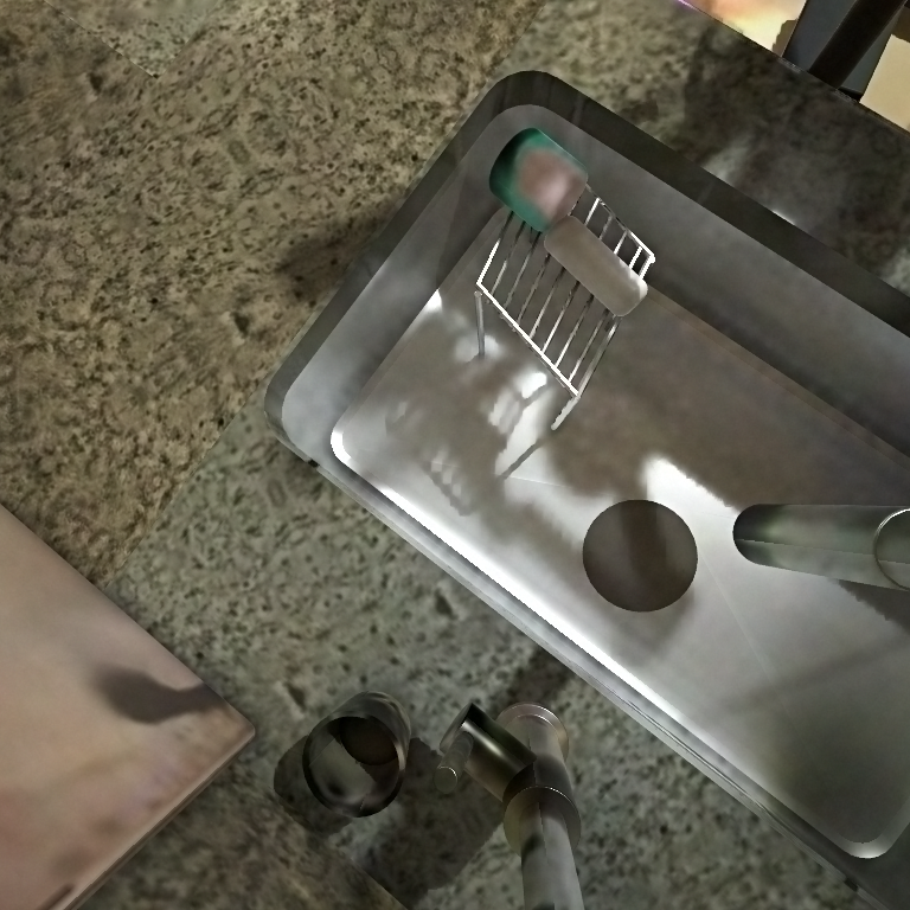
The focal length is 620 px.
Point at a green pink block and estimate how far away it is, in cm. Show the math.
Pixel: (551, 183)
Endpoints: (506, 145), (646, 292)
Size in pixels = sqrt((646 - 506)^2 + (292 - 145)^2) = 203 px
Real size ≈ 13.9 cm
Depth = focal length * real size / size in pixels = 620 * 13.9 / 203 = 42.5 cm
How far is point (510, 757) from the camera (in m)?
0.32
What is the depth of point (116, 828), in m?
0.28
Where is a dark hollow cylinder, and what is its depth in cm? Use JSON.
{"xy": [377, 743], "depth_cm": 41.0}
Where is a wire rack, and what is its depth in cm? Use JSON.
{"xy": [524, 337], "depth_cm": 46.1}
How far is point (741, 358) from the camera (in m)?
0.61
